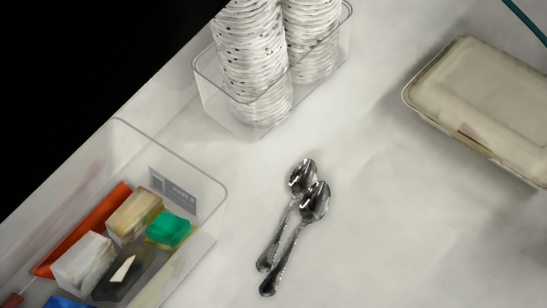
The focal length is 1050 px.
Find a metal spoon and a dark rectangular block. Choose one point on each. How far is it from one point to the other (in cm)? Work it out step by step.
Metal spoon: pixel (307, 171), depth: about 135.2 cm
Dark rectangular block: pixel (142, 262), depth: about 127.7 cm
Offset in the image plane: about 23.1 cm
Depth offset = 135.2 - 127.7 = 7.5 cm
Distance = sqrt(offset in the image plane^2 + depth offset^2) = sqrt(23.1^2 + 7.5^2) = 24.3 cm
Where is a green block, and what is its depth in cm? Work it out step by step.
Position in the image: (163, 226)
Opposite edges: (151, 222), (185, 235)
Size in pixels = sqrt((185 - 151)^2 + (235 - 222)^2) = 36 px
Physical size: about 4.6 cm
Depth = focal length * physical size / size in pixels = 1050 * 4.6 / 36 = 134.2 cm
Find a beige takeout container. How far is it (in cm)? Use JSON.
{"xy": [493, 115], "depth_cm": 131.2}
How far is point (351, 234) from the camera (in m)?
1.311
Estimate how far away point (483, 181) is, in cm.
134.4
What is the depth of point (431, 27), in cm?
148.9
